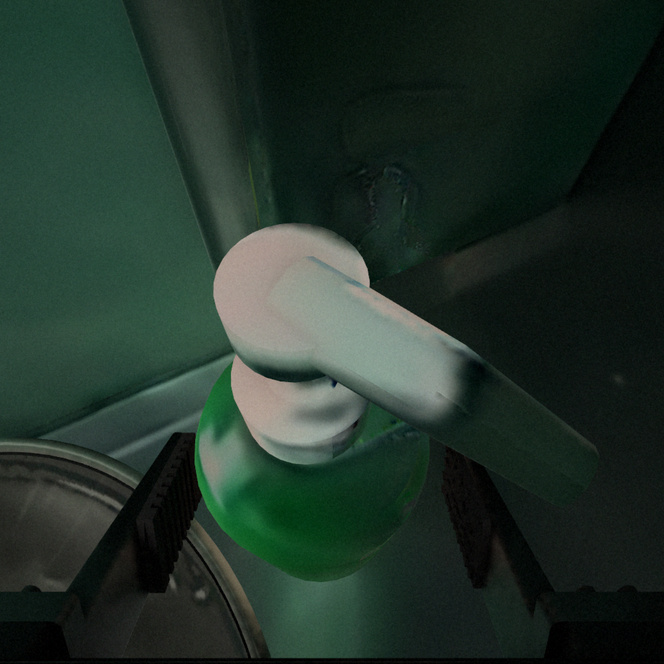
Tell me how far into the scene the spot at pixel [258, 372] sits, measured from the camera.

7.8 cm.

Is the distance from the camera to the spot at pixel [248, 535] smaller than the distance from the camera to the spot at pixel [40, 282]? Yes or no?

Yes.

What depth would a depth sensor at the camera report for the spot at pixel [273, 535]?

11.8 cm.

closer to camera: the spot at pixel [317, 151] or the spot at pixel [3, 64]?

The spot at pixel [3, 64].

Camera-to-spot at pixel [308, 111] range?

16.0 cm.

